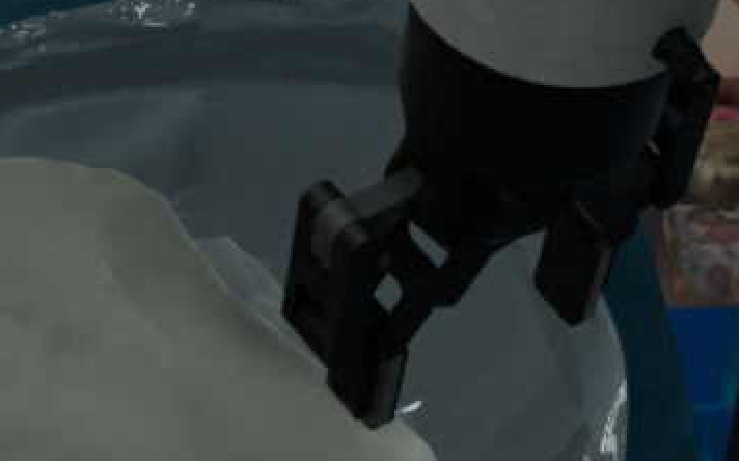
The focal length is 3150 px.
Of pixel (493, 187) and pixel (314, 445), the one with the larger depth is pixel (314, 445).
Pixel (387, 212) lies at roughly 87.8 centimetres from the camera.
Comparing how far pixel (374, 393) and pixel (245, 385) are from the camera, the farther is pixel (245, 385).
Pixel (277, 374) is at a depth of 113.9 centimetres.
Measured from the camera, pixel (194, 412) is 111.9 centimetres away.
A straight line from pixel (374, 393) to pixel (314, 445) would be 18.9 centimetres long.
